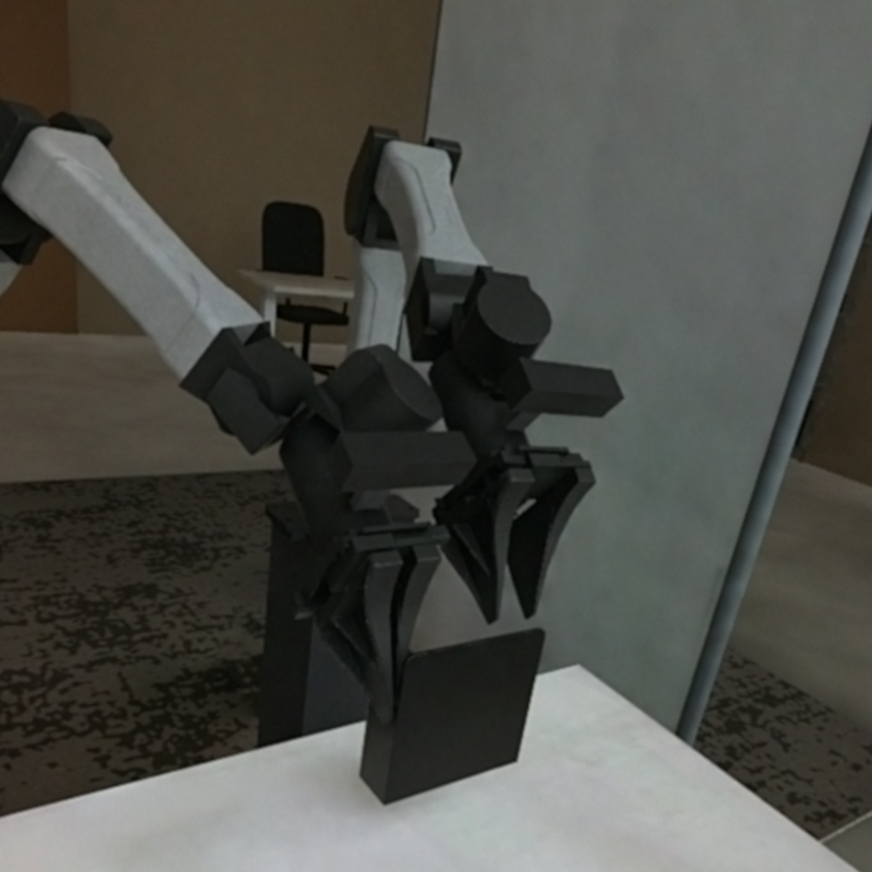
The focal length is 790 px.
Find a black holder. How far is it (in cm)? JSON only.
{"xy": [453, 742], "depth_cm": 57.2}
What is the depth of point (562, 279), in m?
1.447
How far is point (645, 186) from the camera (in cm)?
126.9
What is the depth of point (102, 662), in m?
2.081
